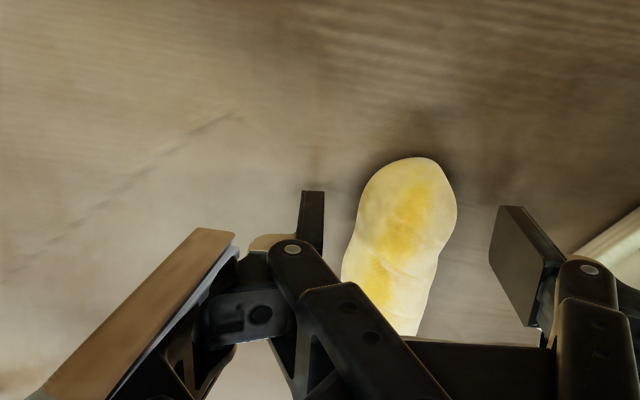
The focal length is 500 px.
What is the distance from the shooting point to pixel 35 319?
218 mm

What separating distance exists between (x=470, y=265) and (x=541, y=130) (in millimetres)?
60

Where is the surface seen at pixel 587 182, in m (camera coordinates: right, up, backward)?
(0.088, 0.006, -0.166)

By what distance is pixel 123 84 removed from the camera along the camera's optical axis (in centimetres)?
14.8

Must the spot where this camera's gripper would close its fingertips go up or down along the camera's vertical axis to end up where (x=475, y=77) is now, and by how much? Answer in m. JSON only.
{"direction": "up", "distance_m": 0.041}

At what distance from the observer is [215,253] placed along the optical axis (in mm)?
109

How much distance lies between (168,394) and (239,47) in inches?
3.76

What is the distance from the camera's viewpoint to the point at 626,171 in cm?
16.3

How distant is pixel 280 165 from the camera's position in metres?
0.165

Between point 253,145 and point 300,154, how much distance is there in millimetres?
15

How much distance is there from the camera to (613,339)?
9.1cm

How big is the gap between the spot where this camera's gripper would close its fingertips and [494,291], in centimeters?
5.9

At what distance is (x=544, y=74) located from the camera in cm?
14.3

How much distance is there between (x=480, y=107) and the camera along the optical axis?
0.150 meters

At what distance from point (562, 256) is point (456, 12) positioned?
70mm

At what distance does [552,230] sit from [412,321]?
0.195 feet

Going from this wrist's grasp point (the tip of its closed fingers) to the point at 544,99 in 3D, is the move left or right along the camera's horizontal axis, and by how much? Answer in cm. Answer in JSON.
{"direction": "right", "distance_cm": 3.7}

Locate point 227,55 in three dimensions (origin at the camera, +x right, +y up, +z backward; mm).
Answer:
(-26, 40, -141)

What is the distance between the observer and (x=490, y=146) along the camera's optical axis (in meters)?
0.158

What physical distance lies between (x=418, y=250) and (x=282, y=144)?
0.053 meters

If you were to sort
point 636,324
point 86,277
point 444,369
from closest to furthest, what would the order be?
point 444,369 < point 636,324 < point 86,277

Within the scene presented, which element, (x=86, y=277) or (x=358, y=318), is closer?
(x=358, y=318)

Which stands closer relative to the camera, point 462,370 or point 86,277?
point 462,370

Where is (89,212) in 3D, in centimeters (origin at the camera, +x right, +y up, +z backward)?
(-8.2, -0.5, -17.9)

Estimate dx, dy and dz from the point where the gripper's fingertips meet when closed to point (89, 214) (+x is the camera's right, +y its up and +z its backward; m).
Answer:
(-0.111, 0.001, -0.009)

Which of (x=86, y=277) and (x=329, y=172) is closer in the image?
(x=329, y=172)

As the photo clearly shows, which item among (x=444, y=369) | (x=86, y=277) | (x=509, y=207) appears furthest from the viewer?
(x=86, y=277)
